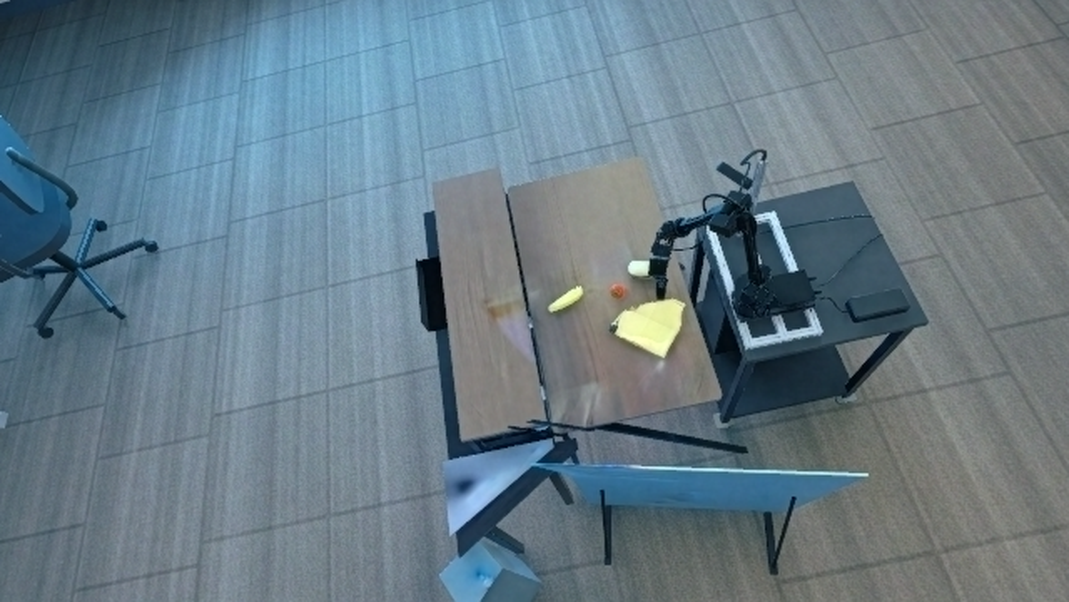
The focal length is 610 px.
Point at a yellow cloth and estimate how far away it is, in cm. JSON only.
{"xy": [642, 326], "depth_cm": 160.8}
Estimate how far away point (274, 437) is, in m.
2.459
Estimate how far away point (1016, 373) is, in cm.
214.4
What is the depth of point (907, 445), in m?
2.090
